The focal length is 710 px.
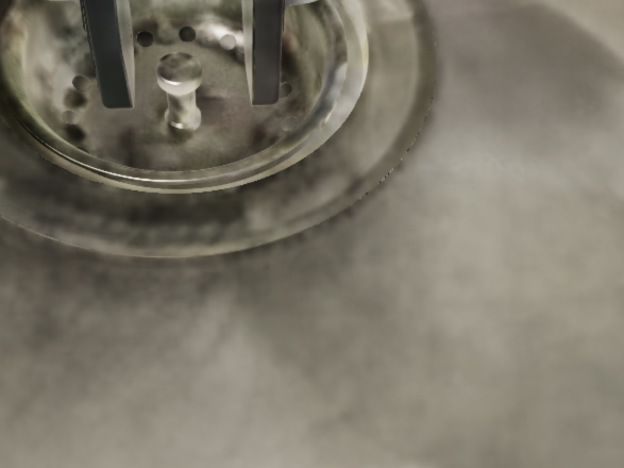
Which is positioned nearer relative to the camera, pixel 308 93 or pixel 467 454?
pixel 467 454

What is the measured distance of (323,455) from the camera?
0.114 meters

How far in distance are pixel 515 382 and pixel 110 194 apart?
0.083 metres

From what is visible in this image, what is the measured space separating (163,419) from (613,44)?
0.438ft

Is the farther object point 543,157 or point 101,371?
point 543,157

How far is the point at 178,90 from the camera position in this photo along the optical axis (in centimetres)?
16.8

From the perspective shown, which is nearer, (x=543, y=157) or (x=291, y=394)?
(x=291, y=394)

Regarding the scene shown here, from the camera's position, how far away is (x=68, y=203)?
0.447 feet

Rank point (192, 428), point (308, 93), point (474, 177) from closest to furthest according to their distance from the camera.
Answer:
1. point (192, 428)
2. point (474, 177)
3. point (308, 93)

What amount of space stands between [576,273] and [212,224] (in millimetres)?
71

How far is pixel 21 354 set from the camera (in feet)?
0.389

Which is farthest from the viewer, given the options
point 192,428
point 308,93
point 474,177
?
point 308,93

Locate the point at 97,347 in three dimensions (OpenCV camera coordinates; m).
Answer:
(-0.036, 0.019, 0.120)

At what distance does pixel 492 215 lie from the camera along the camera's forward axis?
0.142 metres

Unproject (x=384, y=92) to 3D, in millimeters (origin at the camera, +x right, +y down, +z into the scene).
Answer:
(16, -32, 159)

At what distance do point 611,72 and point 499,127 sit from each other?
0.034 m

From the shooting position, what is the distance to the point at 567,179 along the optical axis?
0.148m

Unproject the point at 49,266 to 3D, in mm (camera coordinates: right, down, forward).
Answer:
(-47, 6, 127)

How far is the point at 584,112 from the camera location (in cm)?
15.8

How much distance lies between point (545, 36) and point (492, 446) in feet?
0.329

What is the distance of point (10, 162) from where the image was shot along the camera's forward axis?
140 millimetres

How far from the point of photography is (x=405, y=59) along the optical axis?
6.46 inches

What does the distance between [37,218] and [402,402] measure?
0.246 ft
